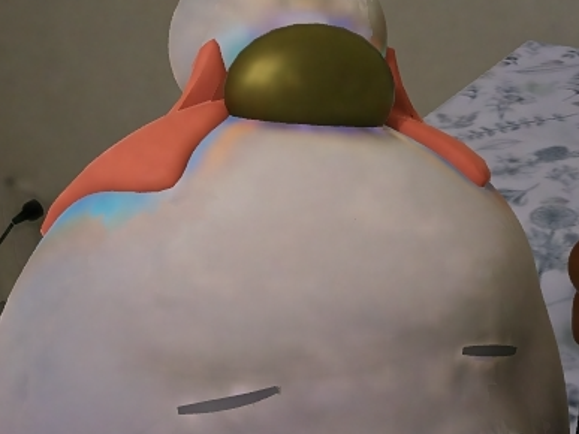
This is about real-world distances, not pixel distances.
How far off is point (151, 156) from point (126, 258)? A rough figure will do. 1 centimetre
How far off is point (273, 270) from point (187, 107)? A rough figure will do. 2 centimetres
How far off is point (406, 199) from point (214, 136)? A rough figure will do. 2 centimetres
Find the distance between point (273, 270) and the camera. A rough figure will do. 9 centimetres
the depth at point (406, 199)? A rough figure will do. 10 centimetres
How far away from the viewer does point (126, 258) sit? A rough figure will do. 9 centimetres
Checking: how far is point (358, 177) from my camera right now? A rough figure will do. 10 centimetres
